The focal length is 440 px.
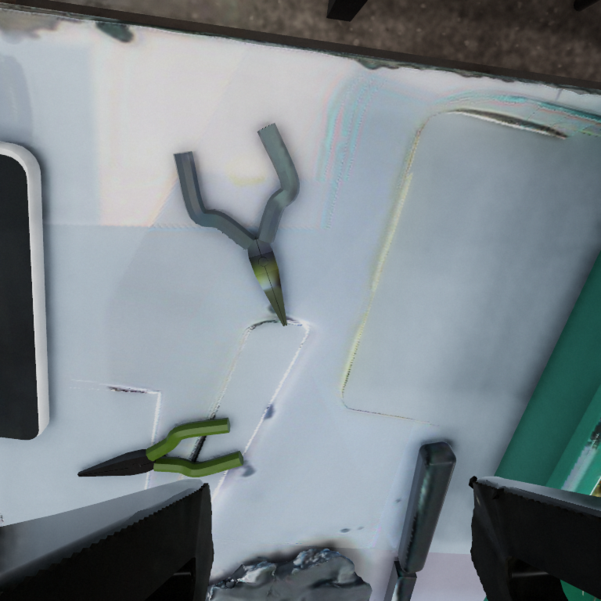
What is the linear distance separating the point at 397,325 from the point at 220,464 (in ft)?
0.464

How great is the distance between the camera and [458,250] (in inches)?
9.27

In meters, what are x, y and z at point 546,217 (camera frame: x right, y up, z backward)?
(0.128, 0.043, -0.230)

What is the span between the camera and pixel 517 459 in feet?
0.905

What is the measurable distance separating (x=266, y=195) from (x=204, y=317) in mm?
76

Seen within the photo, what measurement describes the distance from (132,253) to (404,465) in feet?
0.712

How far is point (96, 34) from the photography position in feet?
0.623

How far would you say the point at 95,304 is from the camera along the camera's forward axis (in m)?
0.240

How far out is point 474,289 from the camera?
0.804 ft

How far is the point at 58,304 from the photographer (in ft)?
0.785

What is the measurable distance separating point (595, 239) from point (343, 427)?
0.585 feet

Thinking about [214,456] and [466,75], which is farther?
[214,456]

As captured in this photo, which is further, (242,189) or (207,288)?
(207,288)

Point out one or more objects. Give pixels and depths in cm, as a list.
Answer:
- grey handled pliers [266, 277]: 23.0 cm
- green handled pliers [198, 429]: 26.8 cm

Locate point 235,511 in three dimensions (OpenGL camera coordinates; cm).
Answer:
(-4.5, -14.7, -30.7)

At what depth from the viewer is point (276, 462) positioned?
290 mm

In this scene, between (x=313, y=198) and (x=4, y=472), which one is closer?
(x=313, y=198)

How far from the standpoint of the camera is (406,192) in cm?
22.2
